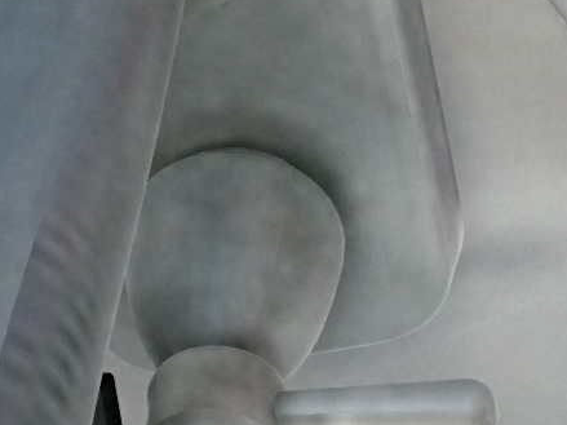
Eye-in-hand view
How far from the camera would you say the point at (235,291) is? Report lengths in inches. 6.0 in
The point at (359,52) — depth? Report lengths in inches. 6.5 in
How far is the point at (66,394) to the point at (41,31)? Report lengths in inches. 1.3 in
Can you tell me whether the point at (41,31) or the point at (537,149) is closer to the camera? the point at (41,31)
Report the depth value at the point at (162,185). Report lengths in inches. 6.5 in
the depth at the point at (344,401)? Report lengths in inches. 5.6 in
